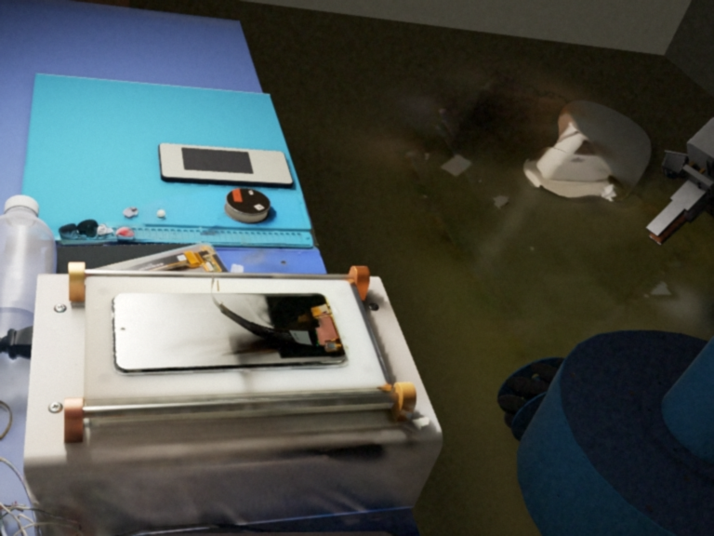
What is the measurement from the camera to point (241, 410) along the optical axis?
519mm

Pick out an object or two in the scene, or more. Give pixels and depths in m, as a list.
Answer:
- white machine [291, 448]: 0.507 m
- phone display [156, 318]: 0.533 m
- spool [241, 211]: 0.819 m

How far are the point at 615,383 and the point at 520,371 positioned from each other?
0.657 feet

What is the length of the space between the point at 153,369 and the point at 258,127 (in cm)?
55.3

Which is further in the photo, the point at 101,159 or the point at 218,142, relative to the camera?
the point at 218,142

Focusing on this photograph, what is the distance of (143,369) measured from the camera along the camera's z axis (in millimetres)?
499

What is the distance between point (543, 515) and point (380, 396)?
3.202 ft

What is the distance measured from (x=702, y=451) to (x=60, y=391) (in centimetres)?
115.0

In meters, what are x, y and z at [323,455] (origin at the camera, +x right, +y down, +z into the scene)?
(-0.022, 0.126, 0.516)

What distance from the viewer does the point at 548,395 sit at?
1.449 metres

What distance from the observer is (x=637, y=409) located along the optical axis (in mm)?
1387

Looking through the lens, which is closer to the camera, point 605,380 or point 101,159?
point 101,159

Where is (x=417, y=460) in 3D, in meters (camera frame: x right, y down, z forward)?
(0.044, 0.137, 0.548)

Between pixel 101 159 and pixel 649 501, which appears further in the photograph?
pixel 649 501

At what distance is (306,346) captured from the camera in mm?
546

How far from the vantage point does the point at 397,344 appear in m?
0.605

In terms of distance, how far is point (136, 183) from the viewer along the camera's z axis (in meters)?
0.838

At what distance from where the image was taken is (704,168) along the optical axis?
31.01 inches
